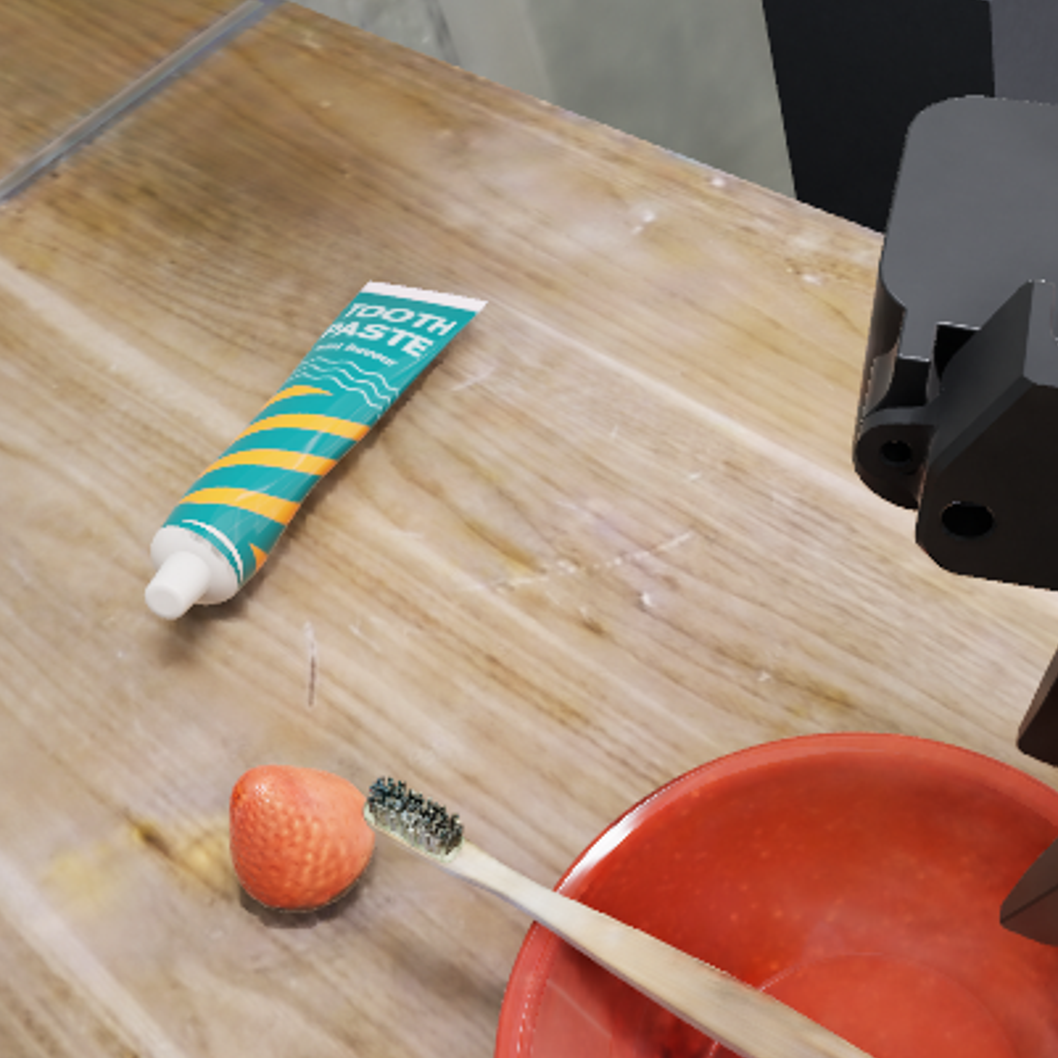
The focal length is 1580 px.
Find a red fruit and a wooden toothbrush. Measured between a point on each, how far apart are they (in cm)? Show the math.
Red fruit: pixel (273, 813), depth ≈ 45.5 cm
Wooden toothbrush: pixel (766, 1035), depth ≈ 38.3 cm
Offset across the image ≈ 14.1 cm
Depth offset = 45.5 − 38.3 = 7.2 cm
Straight-line distance = √(offset across the image² + depth offset²) = √(14.1² + 7.2²) = 15.8 cm
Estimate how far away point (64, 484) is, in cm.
64.0
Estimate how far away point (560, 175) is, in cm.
69.1
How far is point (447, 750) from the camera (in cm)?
51.1
